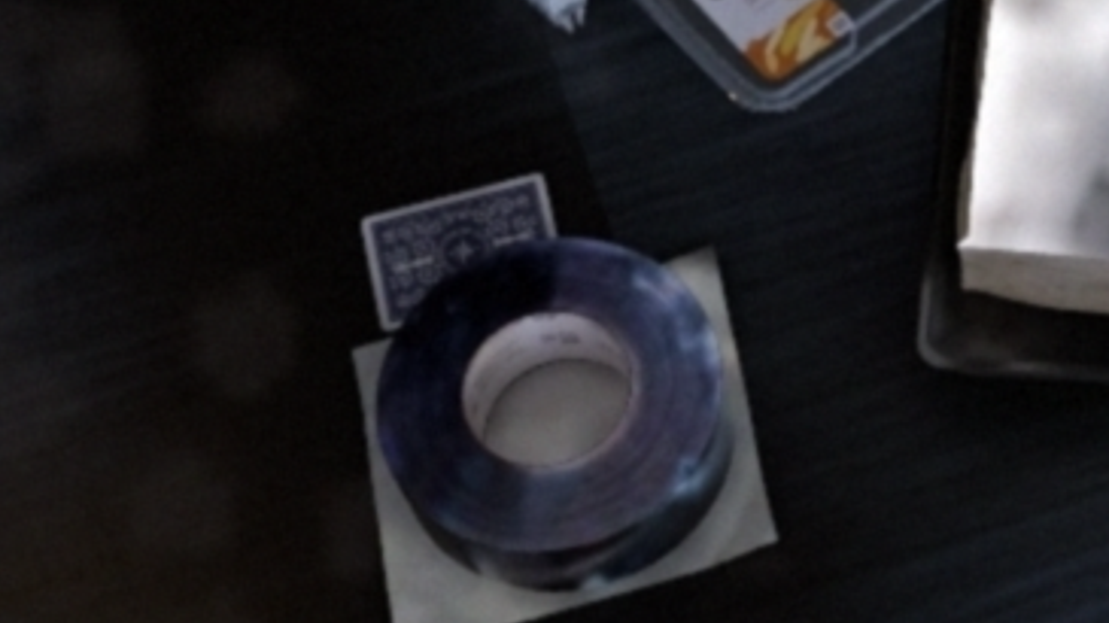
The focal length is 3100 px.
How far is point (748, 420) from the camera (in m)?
1.39
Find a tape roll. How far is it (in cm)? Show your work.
Location: (423, 433)
Opposite edges: (480, 255), (637, 571)
Apparent size = √((637 - 480)² + (571 - 255)²) = 353 px
Physical size ≈ 16.1 cm
Distance = focal length · physical size / apparent size = 3100 · 16.1 / 353 = 141.4 cm
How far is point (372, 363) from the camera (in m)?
1.42
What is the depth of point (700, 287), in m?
1.42
